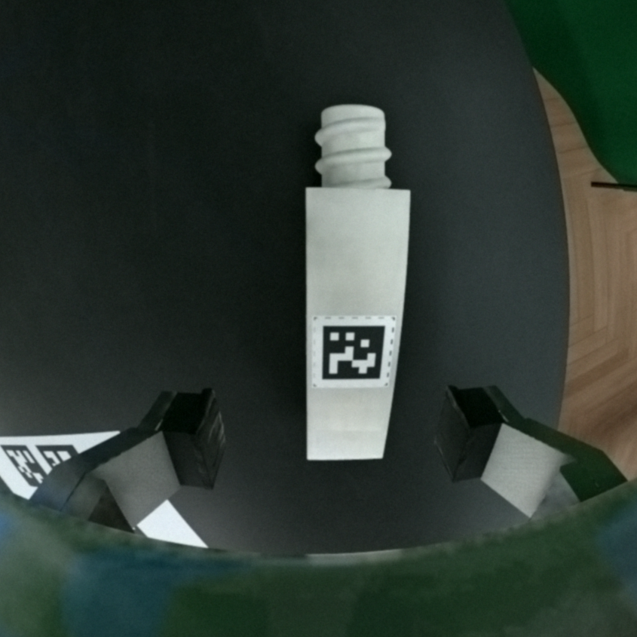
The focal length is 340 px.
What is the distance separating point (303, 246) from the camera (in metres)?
0.12

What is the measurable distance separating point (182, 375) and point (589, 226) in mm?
1204

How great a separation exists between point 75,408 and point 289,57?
0.21 metres

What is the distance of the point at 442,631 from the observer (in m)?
0.02

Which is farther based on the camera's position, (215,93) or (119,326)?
(119,326)

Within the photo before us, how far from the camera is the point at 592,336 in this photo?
0.97 m

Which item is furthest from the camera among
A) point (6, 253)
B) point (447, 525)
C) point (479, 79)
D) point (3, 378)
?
point (447, 525)

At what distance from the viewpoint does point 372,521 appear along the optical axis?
18.9cm

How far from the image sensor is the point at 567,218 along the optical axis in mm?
818

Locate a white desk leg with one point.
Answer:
[350, 394]

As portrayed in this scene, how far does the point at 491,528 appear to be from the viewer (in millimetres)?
203

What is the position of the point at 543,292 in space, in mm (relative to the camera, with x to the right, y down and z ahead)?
(104, -11, 133)

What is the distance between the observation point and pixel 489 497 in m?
0.19

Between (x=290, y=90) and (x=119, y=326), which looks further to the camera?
(x=119, y=326)

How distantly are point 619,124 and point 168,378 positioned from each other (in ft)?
3.60

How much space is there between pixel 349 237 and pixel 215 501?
0.18m

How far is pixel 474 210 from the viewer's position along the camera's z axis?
0.12 m

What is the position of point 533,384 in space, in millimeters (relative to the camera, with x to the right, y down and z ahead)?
(113, 36, 152)
